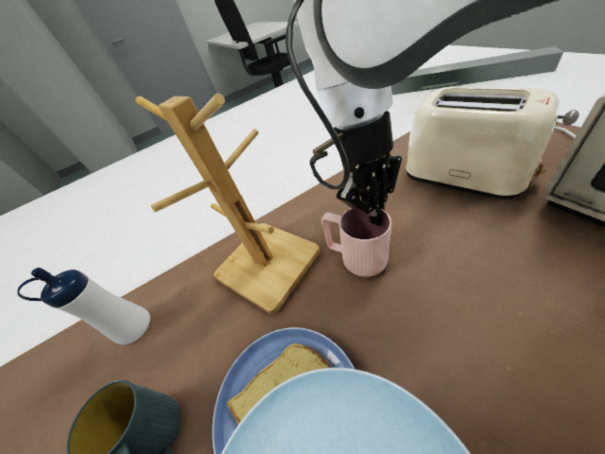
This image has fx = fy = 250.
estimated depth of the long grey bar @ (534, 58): 76.6 centimetres
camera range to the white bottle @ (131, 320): 45.0 centimetres
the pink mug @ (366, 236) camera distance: 47.9 centimetres
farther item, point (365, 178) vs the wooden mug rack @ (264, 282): the wooden mug rack @ (264, 282)
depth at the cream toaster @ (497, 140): 43.4 centimetres
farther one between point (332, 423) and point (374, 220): point (374, 220)
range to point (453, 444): 16.5 centimetres
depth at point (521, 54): 79.4 centimetres
